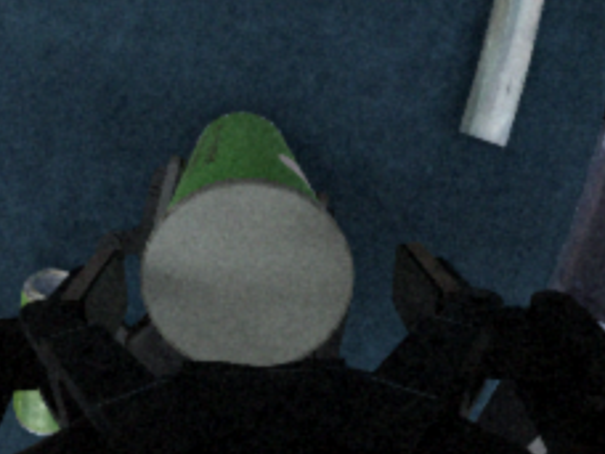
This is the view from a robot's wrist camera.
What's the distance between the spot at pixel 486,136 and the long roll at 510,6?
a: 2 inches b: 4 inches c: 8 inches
b
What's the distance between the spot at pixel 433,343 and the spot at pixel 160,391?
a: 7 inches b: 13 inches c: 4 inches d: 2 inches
d
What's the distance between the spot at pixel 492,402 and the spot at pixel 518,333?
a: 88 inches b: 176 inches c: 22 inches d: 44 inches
c
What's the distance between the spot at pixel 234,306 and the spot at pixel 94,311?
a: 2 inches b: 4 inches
a
